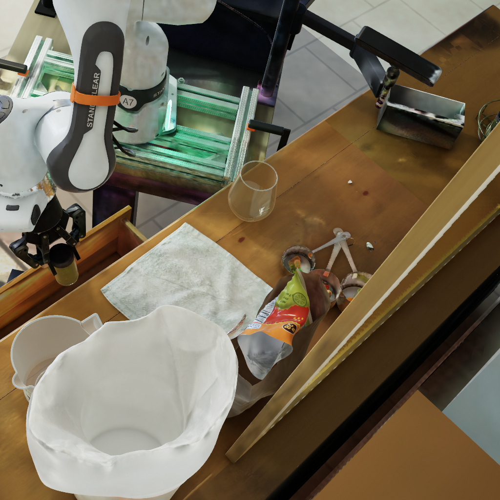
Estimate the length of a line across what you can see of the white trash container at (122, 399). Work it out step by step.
Physical span ≈ 23.0 cm
Endpoints: (34, 389), (228, 412)
Span in the image = √((228 − 34)² + (412 − 389)²) = 195 px
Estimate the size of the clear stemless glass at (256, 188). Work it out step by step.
Physical span ≈ 11.5 cm
Endpoints: (241, 219), (269, 164)
Span in the image = √((269 − 241)² + (219 − 164)²) = 62 px
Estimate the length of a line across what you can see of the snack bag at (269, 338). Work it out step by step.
Physical span ≈ 12.7 cm
Endpoints: (247, 365), (307, 294)
Span in the image = √((307 − 247)² + (365 − 294)²) = 93 px
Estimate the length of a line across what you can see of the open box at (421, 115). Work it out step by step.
Physical span ≈ 10.2 cm
Endpoints: (415, 140), (428, 93)
Span in the image = √((428 − 415)² + (140 − 93)²) = 49 px
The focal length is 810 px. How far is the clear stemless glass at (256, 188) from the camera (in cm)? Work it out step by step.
Distance from the camera = focal length × physical span ÷ span in the image = 810 × 11.5 ÷ 62 = 150.2 cm
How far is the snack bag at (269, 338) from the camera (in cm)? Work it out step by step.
Distance from the camera = focal length × physical span ÷ span in the image = 810 × 12.7 ÷ 93 = 110.6 cm
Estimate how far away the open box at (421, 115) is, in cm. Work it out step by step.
Distance from the camera = focal length × physical span ÷ span in the image = 810 × 10.2 ÷ 49 = 168.6 cm
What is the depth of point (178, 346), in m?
1.047
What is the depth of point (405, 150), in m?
1.721
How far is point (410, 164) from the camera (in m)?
1.701
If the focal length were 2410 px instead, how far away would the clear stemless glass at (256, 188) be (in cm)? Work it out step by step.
Distance from the camera = focal length × physical span ÷ span in the image = 2410 × 11.5 ÷ 62 = 447.0 cm
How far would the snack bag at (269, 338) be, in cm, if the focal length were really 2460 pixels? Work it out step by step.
Distance from the camera = focal length × physical span ÷ span in the image = 2460 × 12.7 ÷ 93 = 335.9 cm
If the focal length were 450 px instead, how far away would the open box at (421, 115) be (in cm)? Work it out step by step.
Distance from the camera = focal length × physical span ÷ span in the image = 450 × 10.2 ÷ 49 = 93.7 cm
